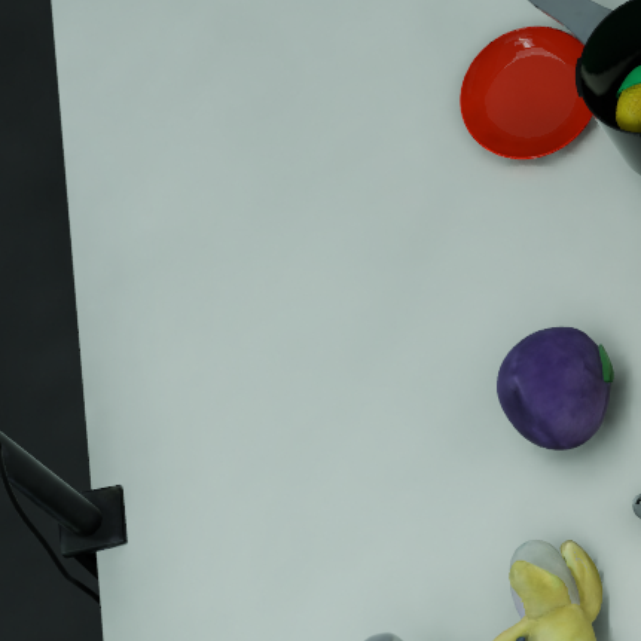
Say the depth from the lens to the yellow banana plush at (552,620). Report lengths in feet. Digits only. 12.7
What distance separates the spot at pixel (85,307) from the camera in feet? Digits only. 13.5
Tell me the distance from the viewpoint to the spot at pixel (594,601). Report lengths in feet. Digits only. 12.8
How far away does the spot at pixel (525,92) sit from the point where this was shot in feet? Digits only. 13.4
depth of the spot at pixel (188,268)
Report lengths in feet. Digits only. 13.5
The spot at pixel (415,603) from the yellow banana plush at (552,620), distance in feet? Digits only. 0.4
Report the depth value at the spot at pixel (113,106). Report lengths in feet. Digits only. 13.7
